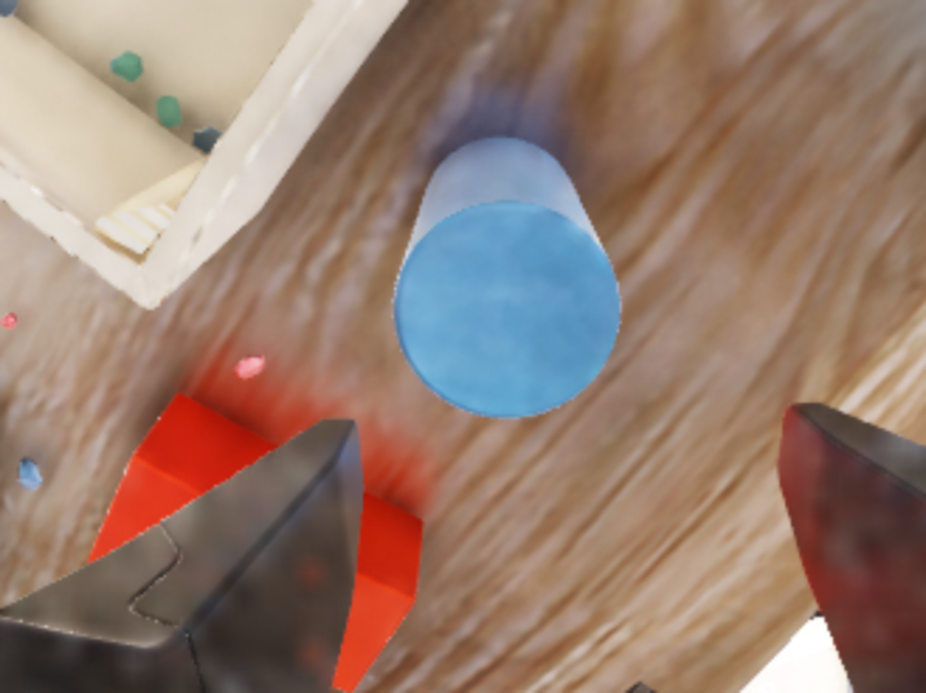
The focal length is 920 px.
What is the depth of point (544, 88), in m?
0.17
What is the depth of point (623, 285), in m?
0.18
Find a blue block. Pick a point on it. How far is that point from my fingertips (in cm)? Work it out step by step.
Where the fingertips would meet: at (575, 455), depth ≈ 10.8 cm
Blue block: at (485, 285), depth ≈ 11.6 cm
Ahead = object depth − fingertip depth = 11.6 − 10.8 = 0.8 cm
Right of the fingertips ≈ -1.1 cm
Down from the fingertips ≈ -2.0 cm
Distance = √(ahead² + right² + down²) = √(0.8² + (-1.1)² + (-2.0)²) = 2.4 cm
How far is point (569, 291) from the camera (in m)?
0.12
